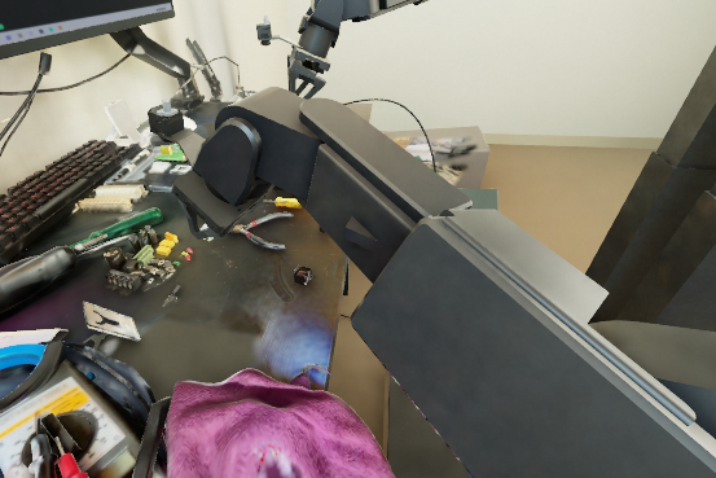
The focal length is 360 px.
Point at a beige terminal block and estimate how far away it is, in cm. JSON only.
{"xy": [121, 205], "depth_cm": 60.2}
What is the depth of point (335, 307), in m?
0.42
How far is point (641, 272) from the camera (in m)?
0.48
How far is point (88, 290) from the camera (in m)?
0.46
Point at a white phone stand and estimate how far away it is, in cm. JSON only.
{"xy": [121, 121], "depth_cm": 78.4}
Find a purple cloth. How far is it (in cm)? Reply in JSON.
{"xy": [218, 439], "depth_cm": 25.2}
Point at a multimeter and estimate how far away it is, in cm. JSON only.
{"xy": [84, 430], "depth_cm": 26.3}
